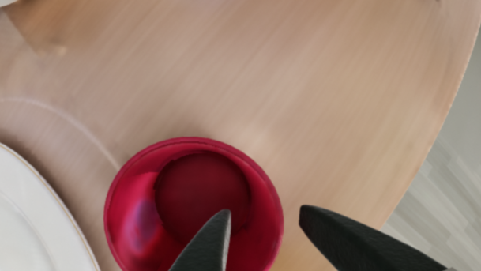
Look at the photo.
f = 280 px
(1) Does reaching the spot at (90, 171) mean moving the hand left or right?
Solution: left
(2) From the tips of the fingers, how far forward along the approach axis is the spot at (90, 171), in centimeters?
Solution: 7.1 centimeters
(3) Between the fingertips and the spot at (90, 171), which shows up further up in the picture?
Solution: the spot at (90, 171)
